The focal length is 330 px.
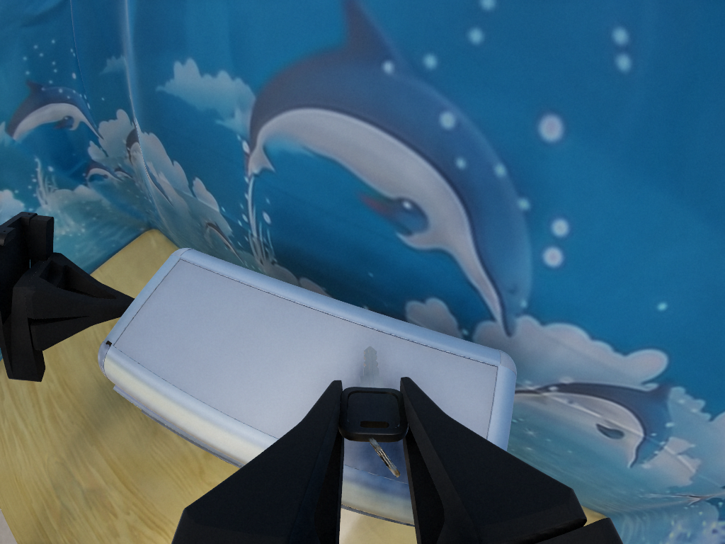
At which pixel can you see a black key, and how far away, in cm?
[382,416], 9.4 cm

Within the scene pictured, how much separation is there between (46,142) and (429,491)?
630 millimetres

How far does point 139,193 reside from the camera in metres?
0.484

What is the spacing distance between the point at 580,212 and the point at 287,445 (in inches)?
4.86

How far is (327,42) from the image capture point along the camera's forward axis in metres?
0.112

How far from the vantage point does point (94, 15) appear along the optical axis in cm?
19.8

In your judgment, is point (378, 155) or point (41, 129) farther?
point (41, 129)

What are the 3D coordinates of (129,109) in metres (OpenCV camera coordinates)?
(-0.299, -0.208, 0.309)

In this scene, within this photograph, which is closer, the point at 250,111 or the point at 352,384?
the point at 352,384

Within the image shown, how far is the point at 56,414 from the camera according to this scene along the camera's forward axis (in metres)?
0.316

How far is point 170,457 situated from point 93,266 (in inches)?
16.30

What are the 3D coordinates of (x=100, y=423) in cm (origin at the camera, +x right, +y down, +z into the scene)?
(-37.6, 21.8, 32.9)

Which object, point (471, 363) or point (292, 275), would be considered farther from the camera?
point (292, 275)

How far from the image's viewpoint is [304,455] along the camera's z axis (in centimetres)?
5.9

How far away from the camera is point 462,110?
10.8 centimetres

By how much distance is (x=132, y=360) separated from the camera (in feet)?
0.425

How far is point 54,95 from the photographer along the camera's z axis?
0.929 feet

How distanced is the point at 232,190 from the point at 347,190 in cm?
12.7
